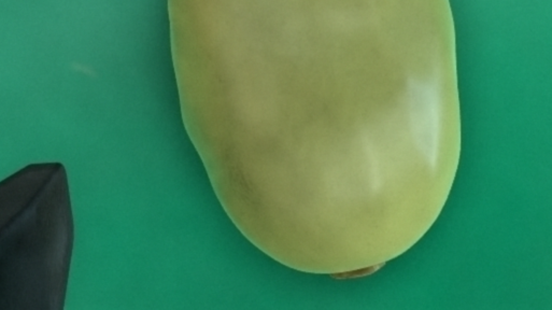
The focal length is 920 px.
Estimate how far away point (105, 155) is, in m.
0.165
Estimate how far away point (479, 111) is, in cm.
16.8
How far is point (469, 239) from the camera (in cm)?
16.7
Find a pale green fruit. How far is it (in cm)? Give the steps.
Pixel: (310, 76)
Edges: (178, 90), (455, 69)
Span in the image = √((455 − 178)² + (90 − 69)²) = 278 px
Real span ≈ 4.1 cm
Depth = focal length × real span ÷ span in the image = 920 × 4.1 ÷ 278 = 13.6 cm
